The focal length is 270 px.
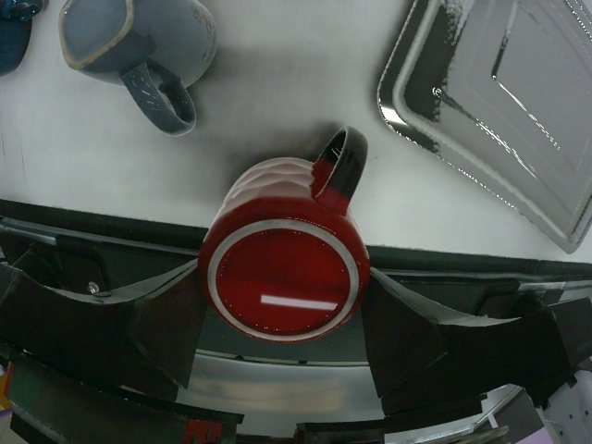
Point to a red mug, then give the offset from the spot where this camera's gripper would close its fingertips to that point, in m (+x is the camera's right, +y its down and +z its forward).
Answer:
(269,274), offset (-0.006, 0.003, -0.022)

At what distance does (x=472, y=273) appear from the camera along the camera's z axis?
25.8cm

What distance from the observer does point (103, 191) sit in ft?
0.62

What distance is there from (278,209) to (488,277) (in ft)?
0.94

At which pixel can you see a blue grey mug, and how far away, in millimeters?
(103,36), 70 millimeters

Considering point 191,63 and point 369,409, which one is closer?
point 191,63

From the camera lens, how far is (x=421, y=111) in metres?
0.17

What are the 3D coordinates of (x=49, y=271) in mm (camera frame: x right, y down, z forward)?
(-266, 53, 202)

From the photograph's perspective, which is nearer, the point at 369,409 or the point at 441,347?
the point at 441,347

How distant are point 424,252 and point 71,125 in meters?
0.34

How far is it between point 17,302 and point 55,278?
0.932 ft

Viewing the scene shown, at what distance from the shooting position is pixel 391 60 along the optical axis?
14.1 cm

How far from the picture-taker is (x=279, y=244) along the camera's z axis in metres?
0.11

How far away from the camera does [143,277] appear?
0.742 ft

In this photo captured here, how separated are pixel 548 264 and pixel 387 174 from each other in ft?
1.04

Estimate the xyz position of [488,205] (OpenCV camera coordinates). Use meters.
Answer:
(0.176, -0.015, 0.203)

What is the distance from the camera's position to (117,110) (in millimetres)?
161

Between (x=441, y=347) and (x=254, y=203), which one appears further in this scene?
(x=254, y=203)

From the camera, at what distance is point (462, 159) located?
16.9 cm
